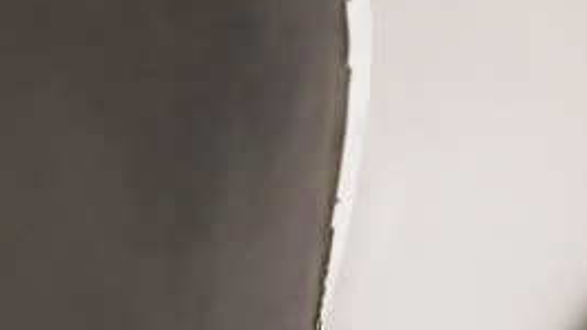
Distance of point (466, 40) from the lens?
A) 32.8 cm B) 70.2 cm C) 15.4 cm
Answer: C
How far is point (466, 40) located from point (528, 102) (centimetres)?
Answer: 1.3 cm
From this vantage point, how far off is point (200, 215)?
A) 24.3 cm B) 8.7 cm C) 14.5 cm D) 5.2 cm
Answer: C
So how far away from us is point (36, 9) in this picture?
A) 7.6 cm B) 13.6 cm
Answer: B
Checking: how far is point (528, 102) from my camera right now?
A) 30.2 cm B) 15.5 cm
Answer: B
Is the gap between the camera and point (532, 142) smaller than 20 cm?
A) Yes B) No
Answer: A
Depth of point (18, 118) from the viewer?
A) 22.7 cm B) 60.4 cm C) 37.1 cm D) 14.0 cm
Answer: D
